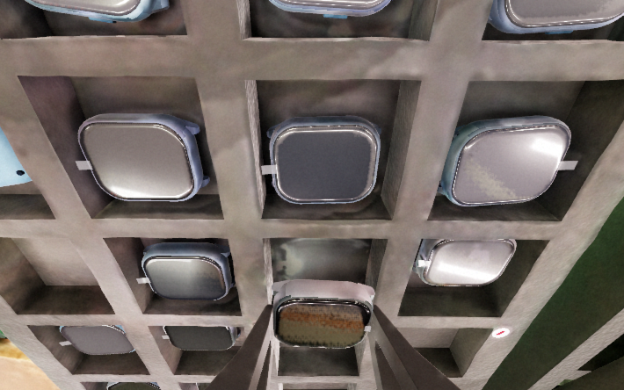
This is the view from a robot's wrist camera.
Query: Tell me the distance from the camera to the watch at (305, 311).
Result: 11.8 cm.
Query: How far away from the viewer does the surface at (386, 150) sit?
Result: 12.6 cm.
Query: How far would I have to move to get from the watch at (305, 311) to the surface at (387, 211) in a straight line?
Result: 5.8 cm.
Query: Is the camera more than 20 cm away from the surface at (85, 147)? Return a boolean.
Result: False
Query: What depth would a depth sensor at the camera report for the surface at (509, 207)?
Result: 13.2 cm.
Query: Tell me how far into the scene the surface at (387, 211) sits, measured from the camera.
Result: 12.7 cm.
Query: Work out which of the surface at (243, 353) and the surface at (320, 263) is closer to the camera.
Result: The surface at (243, 353).
